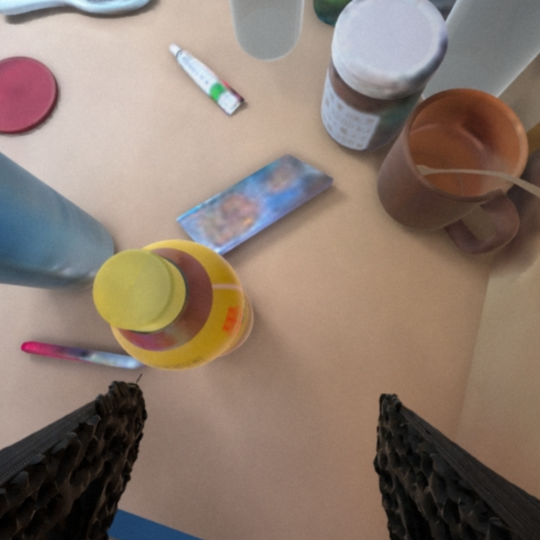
At what distance from the camera does the pen at pixel [61, 352] appear? In m, please.

0.320

depth of the brown mug at pixel [429, 132]
In m, please.

0.324

Does the yellow juice bottle at pixel [218, 318] sit beyond the 0.074 m mark from the camera? (Y/N)

Y

Determine whether the flat blue box at pixel [260, 189] is located at a distance greater than 0.2 m from the camera. (Y/N)

Y

Quick one: depth of point [75, 411]? In m, please.

0.072

How far does the brown mug at pixel [429, 132] sit from the yellow juice bottle at pixel [218, 318]? In m, please.

0.273

distance from camera to point [226, 307]? In m, please.

0.171

